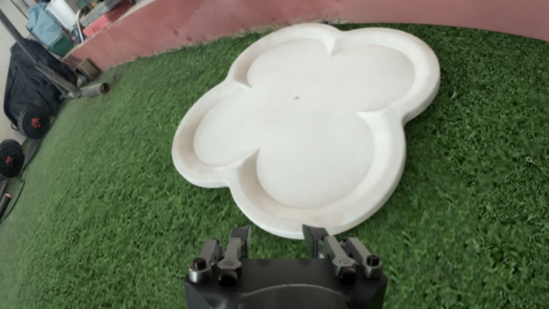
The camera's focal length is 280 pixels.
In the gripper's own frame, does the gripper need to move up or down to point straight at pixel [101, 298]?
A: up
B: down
B: down
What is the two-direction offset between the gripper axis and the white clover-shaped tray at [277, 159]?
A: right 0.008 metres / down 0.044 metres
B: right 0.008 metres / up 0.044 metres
B: right 0.008 metres / up 0.044 metres
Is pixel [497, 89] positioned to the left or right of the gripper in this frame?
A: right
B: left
A: right
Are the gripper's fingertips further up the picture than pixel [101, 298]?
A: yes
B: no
A: yes
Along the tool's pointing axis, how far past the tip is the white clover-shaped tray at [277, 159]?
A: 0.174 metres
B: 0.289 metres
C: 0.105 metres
A: 0.174 metres
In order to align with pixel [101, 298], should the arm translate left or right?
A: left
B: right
A: left
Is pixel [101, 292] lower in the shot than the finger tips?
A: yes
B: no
A: yes
